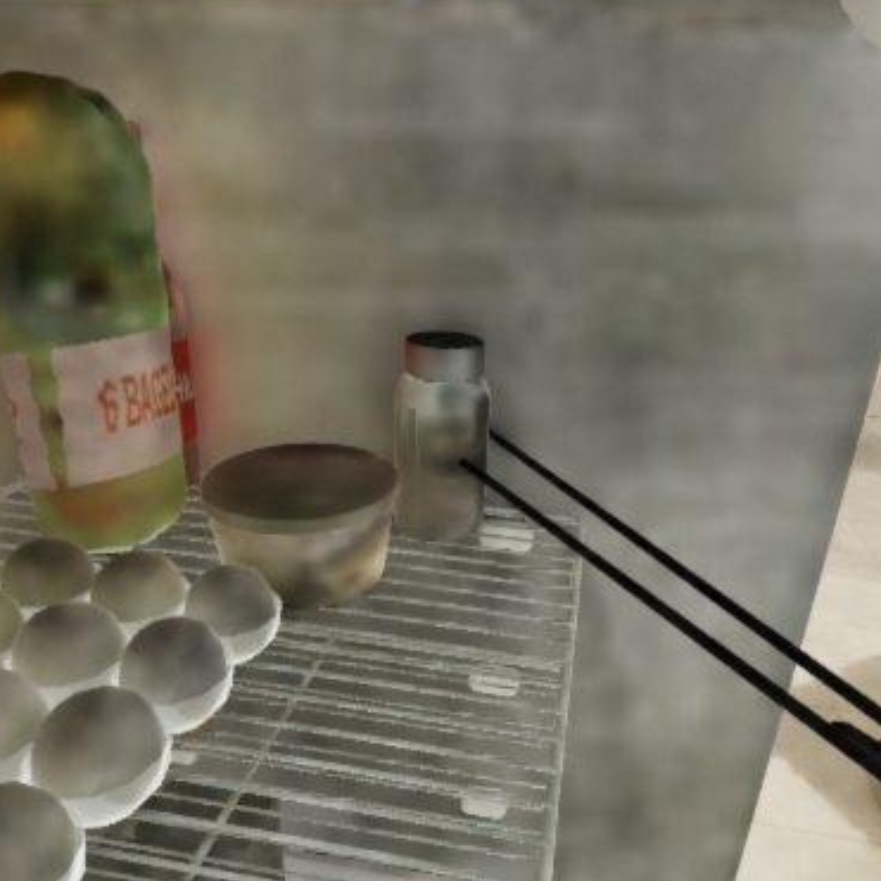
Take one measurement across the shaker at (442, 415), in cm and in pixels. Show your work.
True span ≈ 14.4 cm
Endpoints: (442, 330), (442, 540)
Span in pixels = 540 − 330 = 210 px
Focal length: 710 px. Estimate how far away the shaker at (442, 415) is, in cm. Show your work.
Distance = focal length × true span / span in pixels = 710 × 14.4 / 210 = 48.7 cm
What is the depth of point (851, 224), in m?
0.444
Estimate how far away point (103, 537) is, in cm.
45.3
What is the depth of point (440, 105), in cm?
45.4
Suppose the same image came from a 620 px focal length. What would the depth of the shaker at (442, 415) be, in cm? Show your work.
Distance = focal length × true span / span in pixels = 620 × 14.4 / 210 = 42.5 cm
